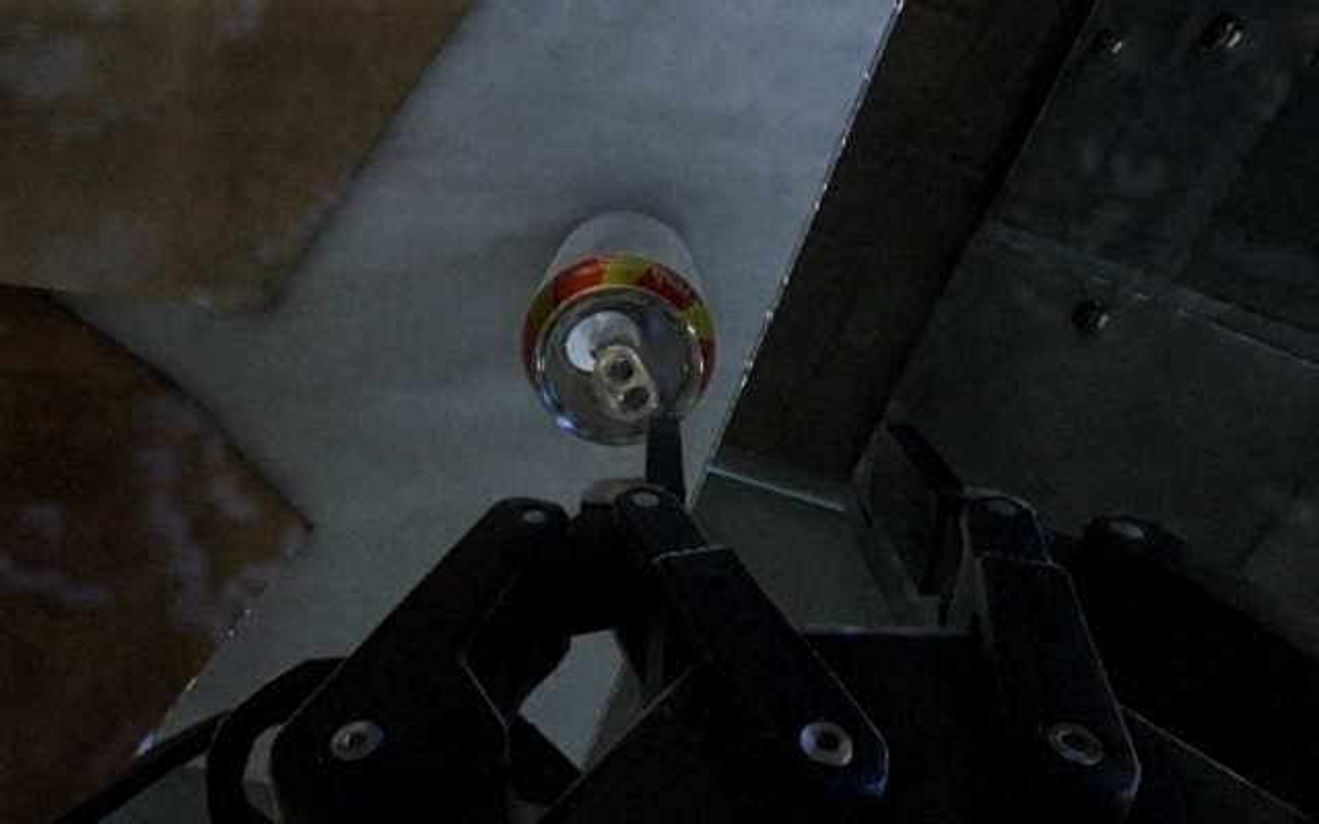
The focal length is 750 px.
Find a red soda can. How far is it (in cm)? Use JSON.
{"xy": [639, 338], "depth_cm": 23.5}
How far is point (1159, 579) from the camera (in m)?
0.113
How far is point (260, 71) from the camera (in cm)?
23.8
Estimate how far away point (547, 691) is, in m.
0.445
